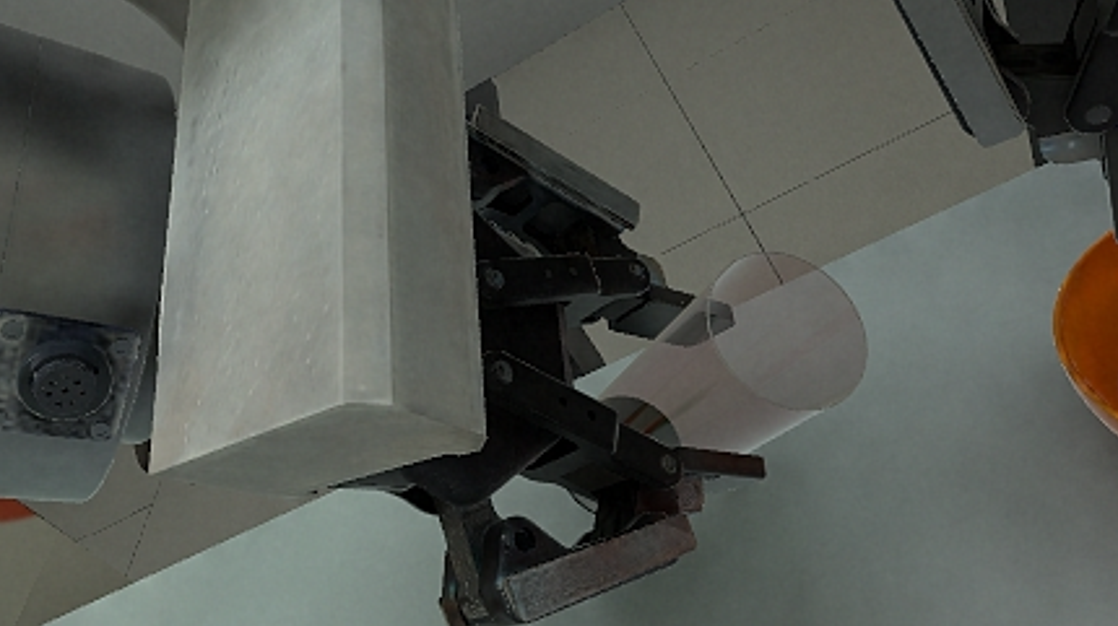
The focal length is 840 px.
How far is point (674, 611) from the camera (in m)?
0.32
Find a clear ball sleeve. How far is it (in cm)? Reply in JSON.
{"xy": [778, 320], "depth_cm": 25.1}
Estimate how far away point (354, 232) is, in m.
0.09
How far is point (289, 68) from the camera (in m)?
0.10
